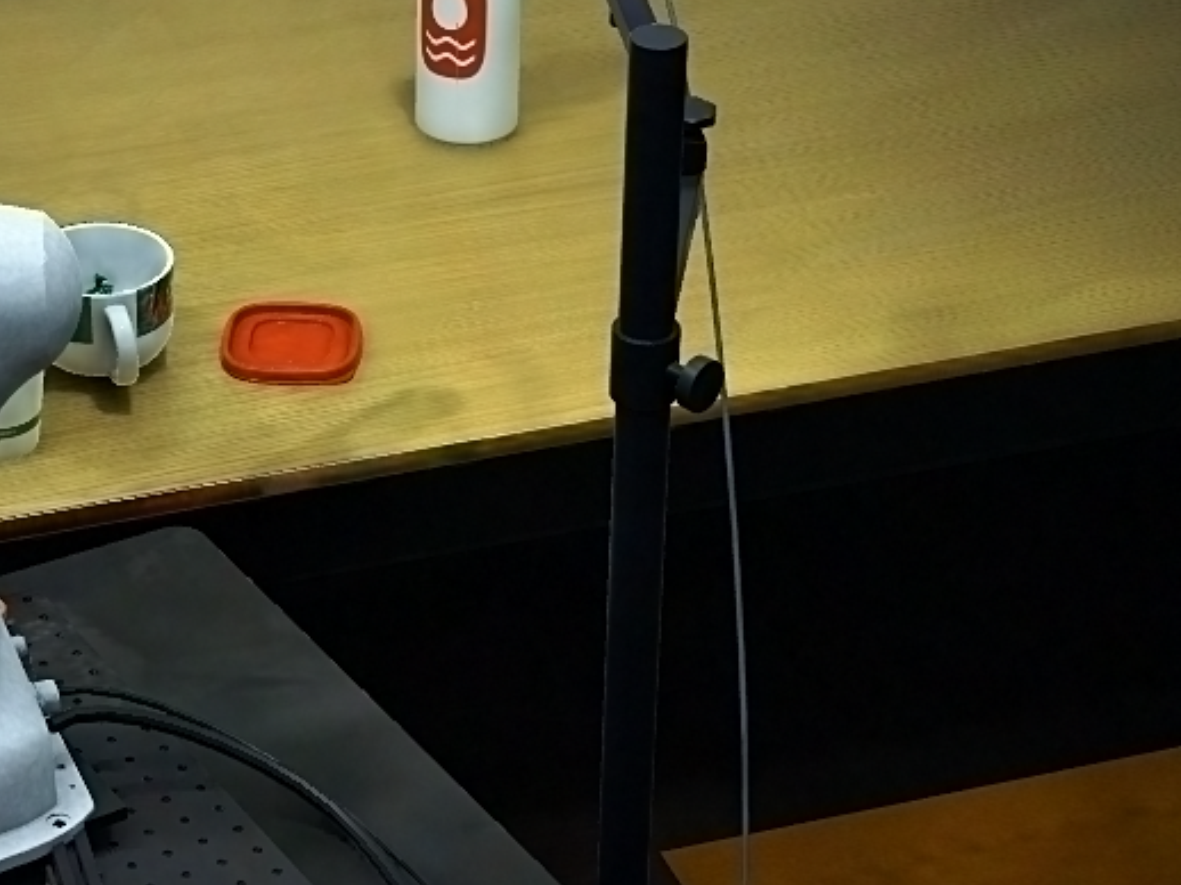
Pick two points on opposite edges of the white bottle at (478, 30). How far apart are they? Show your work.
Actual size ≈ 8.9 cm
Edges: (417, 29), (519, 31)
Size in pixels = √((519 − 417)² + (31 − 29)²) = 102 px
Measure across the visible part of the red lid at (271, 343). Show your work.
Actual size ≈ 11.3 cm
Edges: (221, 343), (362, 343)
Size in pixels = 362 − 221 = 141 px
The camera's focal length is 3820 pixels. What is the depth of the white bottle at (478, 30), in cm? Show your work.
Distance from the camera = focal length × actual size / size in pixels = 3820 × 8.9 / 102 = 333.3 cm
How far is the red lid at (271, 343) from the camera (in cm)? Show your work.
Distance from the camera = focal length × actual size / size in pixels = 3820 × 11.3 / 141 = 306.1 cm
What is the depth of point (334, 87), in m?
3.474
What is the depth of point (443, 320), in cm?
312.3
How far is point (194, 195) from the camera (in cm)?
330.0
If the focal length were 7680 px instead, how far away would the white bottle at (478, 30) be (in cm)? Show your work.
Distance from the camera = focal length × actual size / size in pixels = 7680 × 8.9 / 102 = 670.1 cm
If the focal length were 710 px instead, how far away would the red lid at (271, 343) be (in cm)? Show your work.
Distance from the camera = focal length × actual size / size in pixels = 710 × 11.3 / 141 = 56.9 cm
